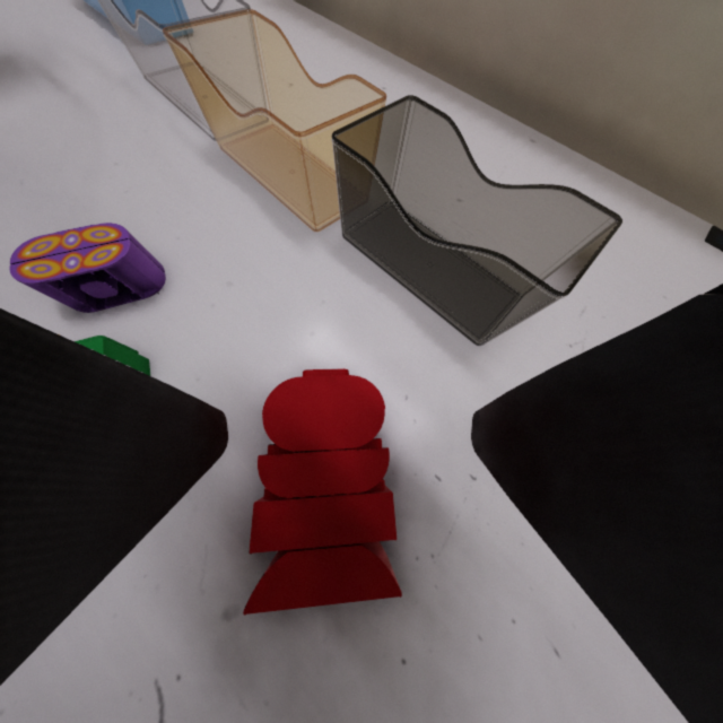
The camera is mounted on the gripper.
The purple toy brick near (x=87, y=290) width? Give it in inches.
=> 1.7 inches
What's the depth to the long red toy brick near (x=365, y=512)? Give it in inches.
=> 4.1 inches
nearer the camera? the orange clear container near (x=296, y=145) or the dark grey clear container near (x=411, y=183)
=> the orange clear container
